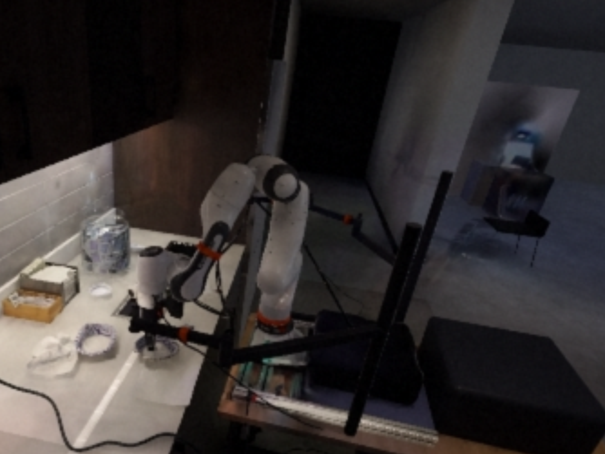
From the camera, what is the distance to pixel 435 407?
4.539 feet

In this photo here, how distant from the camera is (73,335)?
1.280m

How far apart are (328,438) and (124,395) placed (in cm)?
62.9

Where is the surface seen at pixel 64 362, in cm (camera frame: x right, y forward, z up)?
(-74.8, 114.6, -42.4)

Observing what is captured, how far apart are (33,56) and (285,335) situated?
108.9 cm

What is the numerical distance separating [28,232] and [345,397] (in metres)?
1.291

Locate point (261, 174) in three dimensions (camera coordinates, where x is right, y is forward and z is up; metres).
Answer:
(-0.134, 1.195, 0.137)

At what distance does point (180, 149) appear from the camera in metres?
2.065

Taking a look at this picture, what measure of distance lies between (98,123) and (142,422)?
90.5 cm

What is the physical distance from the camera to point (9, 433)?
887 mm

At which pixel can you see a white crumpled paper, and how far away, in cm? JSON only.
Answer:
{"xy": [51, 349], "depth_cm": 114.2}

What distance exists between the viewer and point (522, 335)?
1.631 meters

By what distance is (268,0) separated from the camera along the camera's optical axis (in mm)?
1867

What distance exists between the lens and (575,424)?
50.49 inches

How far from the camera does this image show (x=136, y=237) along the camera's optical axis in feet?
6.879
